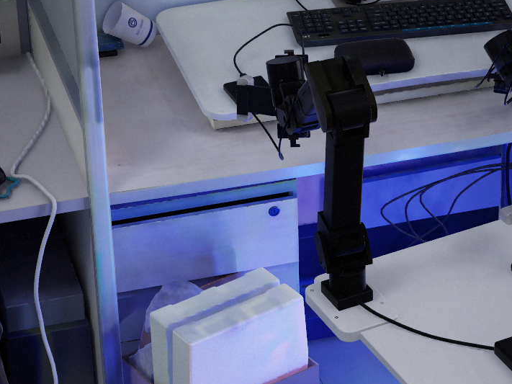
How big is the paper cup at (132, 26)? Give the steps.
Actual size ≈ 11.1 cm
Edge pixels: (105, 13), (153, 37)
Size in pixels = √((153 - 105)² + (37 - 13)²) = 54 px
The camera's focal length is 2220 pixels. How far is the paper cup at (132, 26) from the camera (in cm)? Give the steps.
Depth = focal length × actual size / size in pixels = 2220 × 11.1 / 54 = 456.3 cm
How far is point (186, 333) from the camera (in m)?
4.072
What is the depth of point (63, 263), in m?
4.360
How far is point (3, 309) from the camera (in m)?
4.285
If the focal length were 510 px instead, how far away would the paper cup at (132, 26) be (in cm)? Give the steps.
Depth = focal length × actual size / size in pixels = 510 × 11.1 / 54 = 104.8 cm
